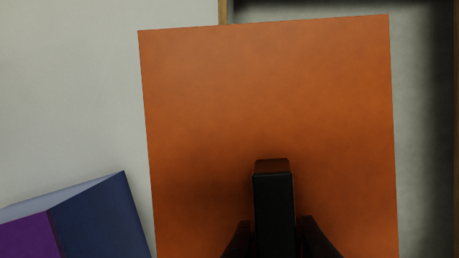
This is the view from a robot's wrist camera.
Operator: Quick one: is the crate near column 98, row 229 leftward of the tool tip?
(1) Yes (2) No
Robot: (1) Yes
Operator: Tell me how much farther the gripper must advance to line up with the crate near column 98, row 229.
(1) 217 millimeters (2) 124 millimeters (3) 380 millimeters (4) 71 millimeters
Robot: (4) 71 millimeters
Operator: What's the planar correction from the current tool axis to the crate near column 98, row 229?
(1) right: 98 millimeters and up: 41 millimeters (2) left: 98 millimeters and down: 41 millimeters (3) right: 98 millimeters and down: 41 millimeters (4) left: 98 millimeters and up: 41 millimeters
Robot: (2) left: 98 millimeters and down: 41 millimeters
